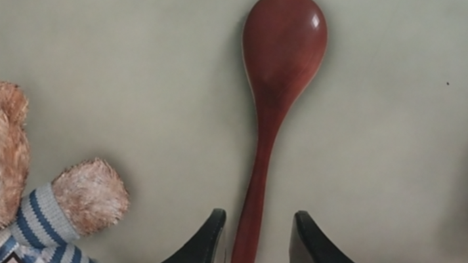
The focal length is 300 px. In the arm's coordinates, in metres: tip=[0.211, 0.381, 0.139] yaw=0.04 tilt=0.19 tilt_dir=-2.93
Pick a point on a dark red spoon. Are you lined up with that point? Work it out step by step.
Dark red spoon: at (281, 75)
Where the gripper would land: (276, 173)
Gap right in the picture ≈ -0.001 m
Gap up in the picture ≈ 0.059 m
Picture right, in the arm's axes = (cos(yaw), sin(yaw)) = (cos(0.04), sin(0.04)) = (0.999, 0.040)
Picture up, in the arm's axes = (-sin(yaw), cos(yaw)) = (-0.040, 0.999)
Move = gap right · picture right + gap up · picture up = -0.001 · (0.999, 0.040) + 0.059 · (-0.040, 0.999) = (-0.003, 0.059) m
Goal = tip + move = (0.211, 0.381) + (-0.003, 0.059) = (0.208, 0.440) m
Distance to move = √((-0.003)² + 0.059²) = 0.059 m
Lined up (within 0.02 m)? 0.059 ≥ 0.02, so no
